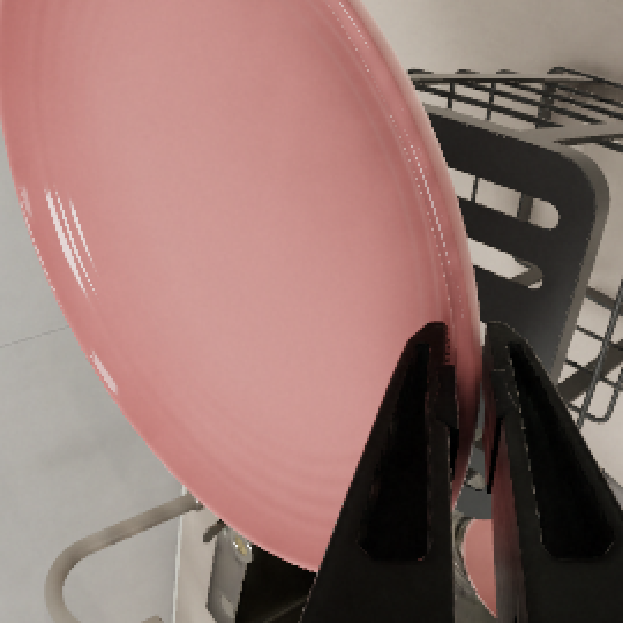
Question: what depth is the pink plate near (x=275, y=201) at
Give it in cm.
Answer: 14.9 cm

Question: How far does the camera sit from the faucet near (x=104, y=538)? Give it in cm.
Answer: 67.7 cm

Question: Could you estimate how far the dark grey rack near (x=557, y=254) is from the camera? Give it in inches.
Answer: 6.7 in

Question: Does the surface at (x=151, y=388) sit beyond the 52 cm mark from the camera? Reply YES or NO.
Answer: NO

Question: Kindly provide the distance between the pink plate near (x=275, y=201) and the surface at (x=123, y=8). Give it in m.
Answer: 0.064 m

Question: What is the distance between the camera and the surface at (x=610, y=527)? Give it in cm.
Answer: 7.3 cm

